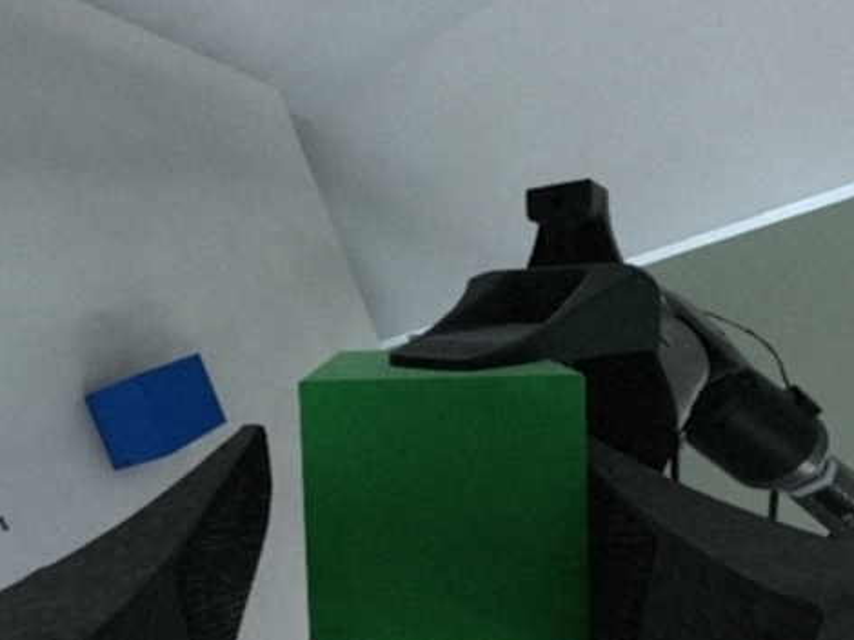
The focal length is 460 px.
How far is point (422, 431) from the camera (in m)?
0.079
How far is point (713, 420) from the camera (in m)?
0.243
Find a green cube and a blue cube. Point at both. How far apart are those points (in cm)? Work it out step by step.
Green cube: pixel (395, 462), depth ≈ 8.0 cm
Blue cube: pixel (137, 422), depth ≈ 25.6 cm
Offset across the image ≈ 14.2 cm
Depth offset = 25.6 - 8.0 = 17.6 cm
Total distance = sqrt(offset across the image^2 + depth offset^2) = sqrt(14.2^2 + 17.6^2) = 22.6 cm
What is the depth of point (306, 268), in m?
0.537
